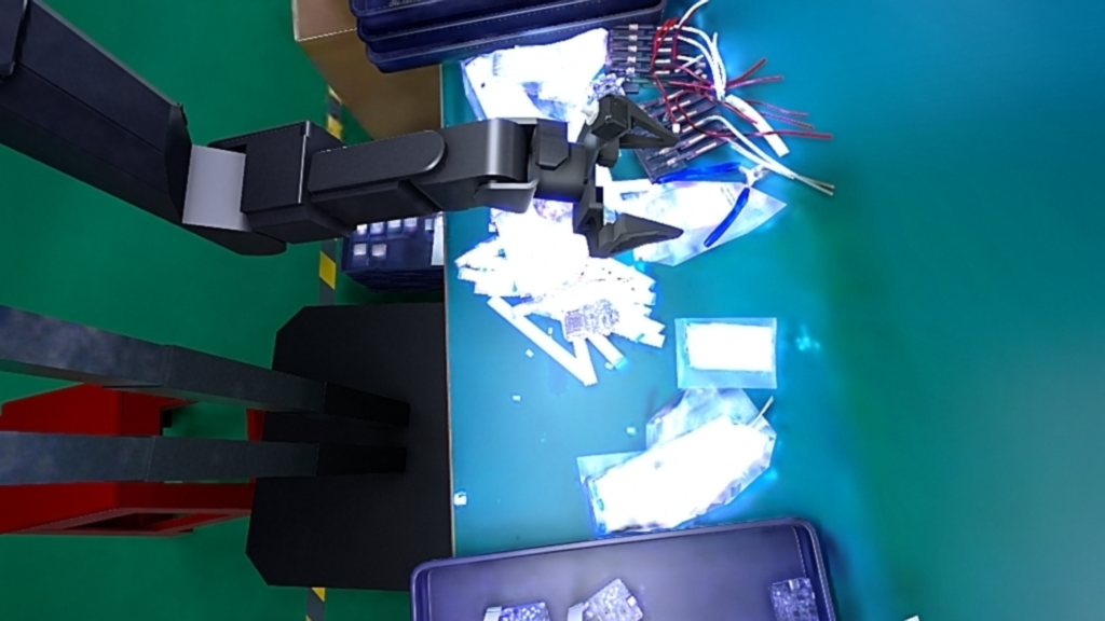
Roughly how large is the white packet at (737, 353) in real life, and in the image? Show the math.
Real size ≈ 10.1 cm
Edges: (676, 353), (774, 353)
Size in pixels = 774 − 676 = 98 px
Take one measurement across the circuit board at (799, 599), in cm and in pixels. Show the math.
Real size ≈ 3.9 cm
Edges: (772, 605), (814, 597)
Size in pixels = √((814 − 772)² + (605 − 597)²) = 43 px
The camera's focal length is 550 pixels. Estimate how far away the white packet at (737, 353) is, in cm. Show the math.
Distance = focal length × real size / size in pixels = 550 × 10.1 / 98 = 56.7 cm
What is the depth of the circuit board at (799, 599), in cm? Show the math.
Distance = focal length × real size / size in pixels = 550 × 3.9 / 43 = 49.9 cm
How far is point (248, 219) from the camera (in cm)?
56.4
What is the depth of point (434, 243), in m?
1.363
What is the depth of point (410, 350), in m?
1.242
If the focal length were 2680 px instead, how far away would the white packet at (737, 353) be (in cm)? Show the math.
Distance = focal length × real size / size in pixels = 2680 × 10.1 / 98 = 276.2 cm
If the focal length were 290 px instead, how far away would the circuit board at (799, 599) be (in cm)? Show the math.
Distance = focal length × real size / size in pixels = 290 × 3.9 / 43 = 26.3 cm
